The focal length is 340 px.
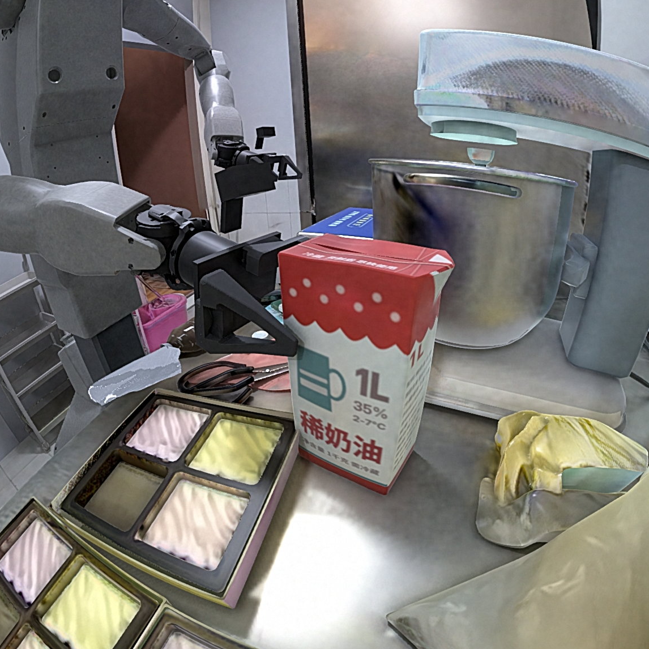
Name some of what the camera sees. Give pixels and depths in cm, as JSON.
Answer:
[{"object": "cake box", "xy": [90, 617], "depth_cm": 12.7}, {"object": "black handled scissors", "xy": [199, 388], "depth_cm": 38.9}]

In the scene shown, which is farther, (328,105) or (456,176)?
(328,105)

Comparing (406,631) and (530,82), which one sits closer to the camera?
(406,631)

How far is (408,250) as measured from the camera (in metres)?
0.214

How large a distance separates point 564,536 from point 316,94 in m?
1.006

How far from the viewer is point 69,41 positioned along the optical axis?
30.6 cm

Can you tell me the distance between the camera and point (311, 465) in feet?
0.974

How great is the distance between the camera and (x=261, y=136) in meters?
0.701

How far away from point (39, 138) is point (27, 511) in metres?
0.560

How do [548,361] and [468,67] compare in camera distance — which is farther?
[548,361]

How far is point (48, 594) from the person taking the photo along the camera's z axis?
0.126m

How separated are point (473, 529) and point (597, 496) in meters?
0.107

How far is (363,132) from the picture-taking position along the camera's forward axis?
794 mm

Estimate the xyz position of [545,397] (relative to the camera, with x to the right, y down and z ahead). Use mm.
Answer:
(236, 74, 302)

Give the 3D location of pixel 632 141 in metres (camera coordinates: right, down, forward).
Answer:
(0.280, -0.168, 0.184)

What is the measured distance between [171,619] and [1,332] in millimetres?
1754

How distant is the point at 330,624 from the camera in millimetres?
165

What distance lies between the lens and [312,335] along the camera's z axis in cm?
22.8
